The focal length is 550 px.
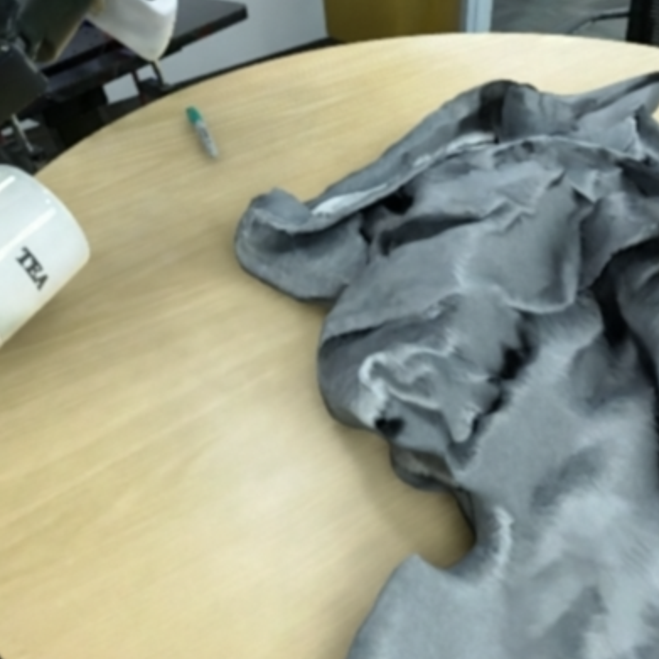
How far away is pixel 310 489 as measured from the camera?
32.3 cm

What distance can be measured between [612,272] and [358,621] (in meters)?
0.24

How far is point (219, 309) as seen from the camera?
0.45m

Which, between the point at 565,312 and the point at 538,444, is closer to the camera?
the point at 538,444

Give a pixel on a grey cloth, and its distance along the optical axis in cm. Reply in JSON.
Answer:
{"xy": [538, 349], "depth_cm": 31.4}

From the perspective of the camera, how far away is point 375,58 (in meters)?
0.81

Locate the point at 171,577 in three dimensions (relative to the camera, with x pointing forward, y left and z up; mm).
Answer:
(293, 86, -136)

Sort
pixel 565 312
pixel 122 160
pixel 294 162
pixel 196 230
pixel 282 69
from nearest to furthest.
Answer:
pixel 565 312 < pixel 196 230 < pixel 294 162 < pixel 122 160 < pixel 282 69

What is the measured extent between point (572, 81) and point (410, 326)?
0.53m

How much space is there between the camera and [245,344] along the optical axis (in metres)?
0.42

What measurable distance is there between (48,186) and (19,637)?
49.5 centimetres

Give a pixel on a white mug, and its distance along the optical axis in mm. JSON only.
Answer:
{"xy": [10, 246], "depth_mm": 390}

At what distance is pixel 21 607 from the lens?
0.29m

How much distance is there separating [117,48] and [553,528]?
32.42 inches

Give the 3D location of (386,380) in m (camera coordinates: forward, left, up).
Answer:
(0.282, -0.030, -0.028)

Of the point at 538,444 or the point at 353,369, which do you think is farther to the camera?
the point at 353,369

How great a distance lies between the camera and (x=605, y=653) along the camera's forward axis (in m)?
0.22

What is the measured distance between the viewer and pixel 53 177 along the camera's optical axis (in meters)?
0.65

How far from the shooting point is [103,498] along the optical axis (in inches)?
13.17
